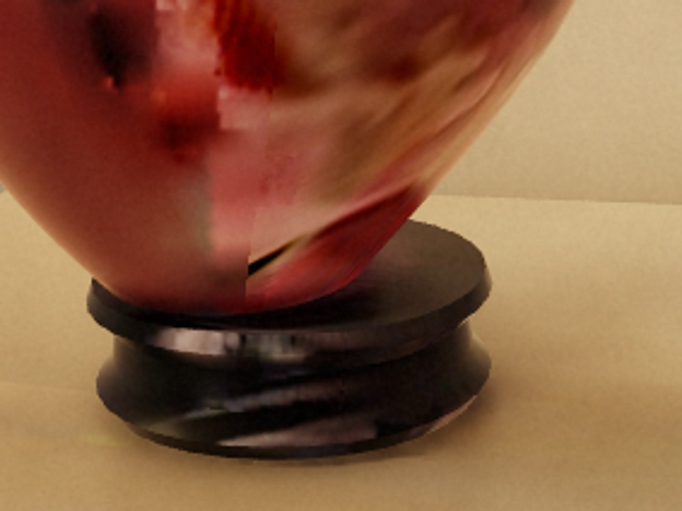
[request] Seen from the camera, which is farther off, the surface at (x=42, y=59) or the surface at (x=215, y=333)?
[reply] The surface at (x=215, y=333) is further away.
[request] Compute the depth of the black vase stand at (x=261, y=369) in camera coordinates. Give it in cm.
[reply] Looks like 48.3 centimetres.
[request] Please give distance of the black vase stand at (x=261, y=369) from the surface at (x=42, y=59). Give it in cm.
[reply] About 12.2 centimetres, straight-line.
[request] Pick the nearer of the surface at (x=165, y=331) and the surface at (x=328, y=114).
[reply] The surface at (x=328, y=114), by the look of it.
[request] How far into the scene is the surface at (x=107, y=78), counting from the camera? Give it in cm.
[reply] Estimated at 41.0 centimetres.
